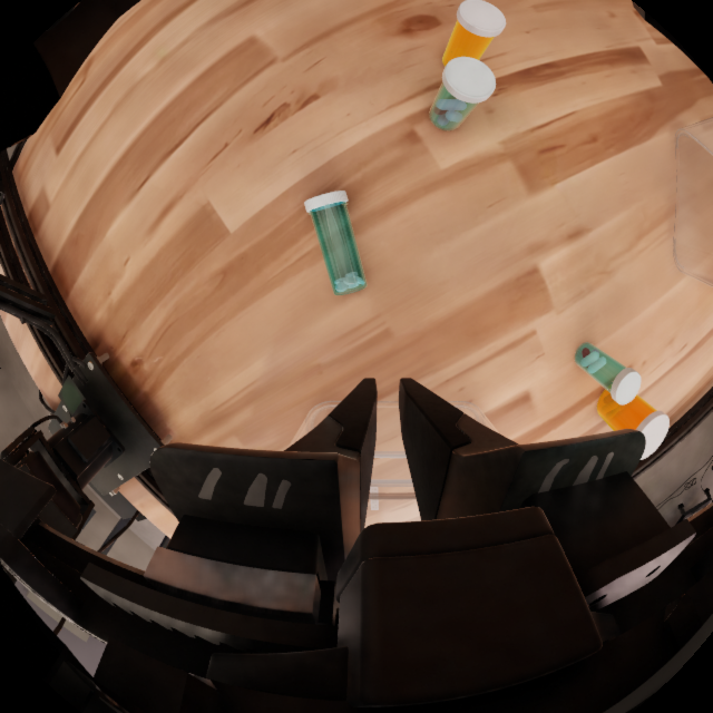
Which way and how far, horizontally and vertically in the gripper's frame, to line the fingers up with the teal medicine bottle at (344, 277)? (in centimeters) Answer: left by 1.9cm, then up by 2.7cm
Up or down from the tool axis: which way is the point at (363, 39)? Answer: up
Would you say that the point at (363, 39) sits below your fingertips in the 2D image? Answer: no
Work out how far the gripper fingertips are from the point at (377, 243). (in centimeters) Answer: around 12.0cm
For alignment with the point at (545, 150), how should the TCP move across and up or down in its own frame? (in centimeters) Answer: right by 12.0cm, then up by 12.7cm
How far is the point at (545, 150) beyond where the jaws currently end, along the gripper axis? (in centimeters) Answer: around 10.6cm
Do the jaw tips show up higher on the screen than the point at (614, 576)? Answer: yes
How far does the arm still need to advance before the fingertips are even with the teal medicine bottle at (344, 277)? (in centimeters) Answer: around 8.8cm
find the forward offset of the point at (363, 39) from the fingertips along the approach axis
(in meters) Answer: around 0.113m
